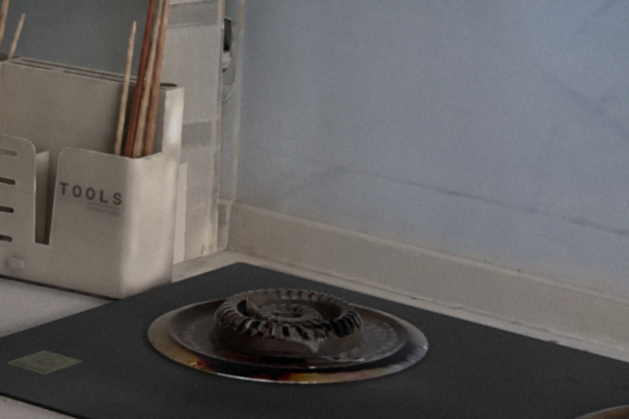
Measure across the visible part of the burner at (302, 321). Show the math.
Real span ≈ 11.9 cm
Endpoints: (213, 321), (362, 321)
Apparent span = 362 − 213 = 149 px
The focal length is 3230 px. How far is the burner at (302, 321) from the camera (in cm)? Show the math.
Depth = focal length × real span ÷ apparent span = 3230 × 11.9 ÷ 149 = 258.0 cm
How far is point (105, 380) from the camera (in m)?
2.483
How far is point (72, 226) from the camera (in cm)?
271.3
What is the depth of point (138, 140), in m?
2.708
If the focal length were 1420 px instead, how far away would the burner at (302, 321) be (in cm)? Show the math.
Depth = focal length × real span ÷ apparent span = 1420 × 11.9 ÷ 149 = 113.4 cm
